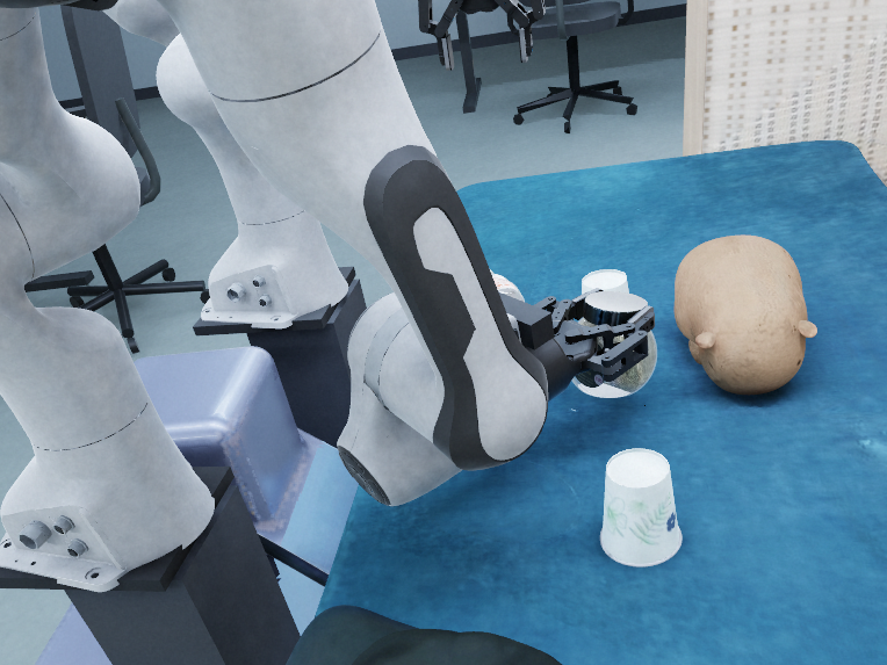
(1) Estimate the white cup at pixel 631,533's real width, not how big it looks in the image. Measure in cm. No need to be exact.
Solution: 6
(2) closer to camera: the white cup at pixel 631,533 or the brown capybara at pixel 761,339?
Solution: white cup
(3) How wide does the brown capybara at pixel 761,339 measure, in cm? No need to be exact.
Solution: 13
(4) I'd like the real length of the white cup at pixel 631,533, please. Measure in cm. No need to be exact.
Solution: 10
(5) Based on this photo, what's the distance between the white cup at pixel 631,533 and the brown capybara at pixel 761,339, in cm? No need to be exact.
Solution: 27
